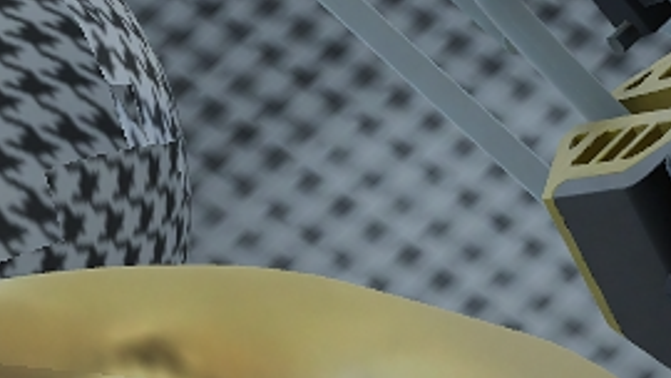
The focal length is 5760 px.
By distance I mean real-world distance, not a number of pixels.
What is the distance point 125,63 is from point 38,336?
21.6 centimetres

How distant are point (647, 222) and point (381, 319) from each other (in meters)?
0.786

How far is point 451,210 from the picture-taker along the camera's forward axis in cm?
205.2

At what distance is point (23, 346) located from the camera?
1.773 meters

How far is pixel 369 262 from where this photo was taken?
204.1cm

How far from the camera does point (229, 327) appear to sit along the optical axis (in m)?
1.811

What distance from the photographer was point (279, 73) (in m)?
2.089

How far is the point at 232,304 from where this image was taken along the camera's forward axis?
182.4 centimetres

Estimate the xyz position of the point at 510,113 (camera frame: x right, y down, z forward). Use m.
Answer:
(0.063, -0.027, 2.074)

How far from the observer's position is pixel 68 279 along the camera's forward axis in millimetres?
1827

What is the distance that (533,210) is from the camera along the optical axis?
2.050 m

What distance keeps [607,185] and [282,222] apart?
3.230ft

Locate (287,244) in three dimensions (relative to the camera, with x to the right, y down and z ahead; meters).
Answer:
(-0.017, 0.020, 2.047)

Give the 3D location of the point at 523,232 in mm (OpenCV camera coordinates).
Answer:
(67, 15, 2045)

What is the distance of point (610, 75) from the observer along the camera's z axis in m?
2.081
